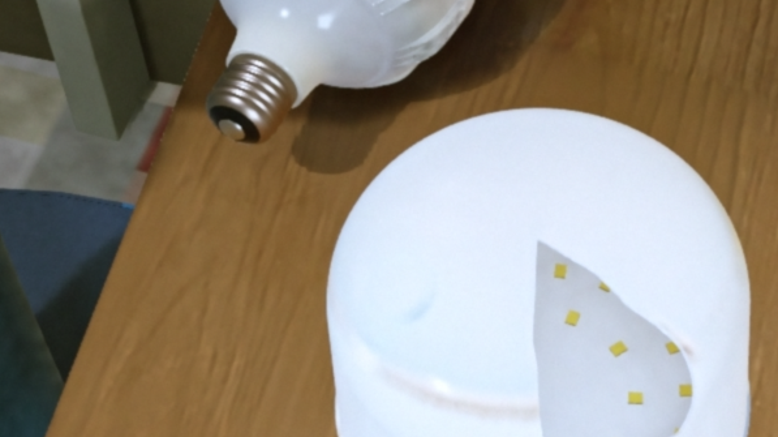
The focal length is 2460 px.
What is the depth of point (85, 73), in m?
1.784
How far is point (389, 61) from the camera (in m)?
0.853
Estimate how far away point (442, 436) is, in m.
0.511
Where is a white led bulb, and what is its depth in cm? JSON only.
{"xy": [491, 390], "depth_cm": 50.9}
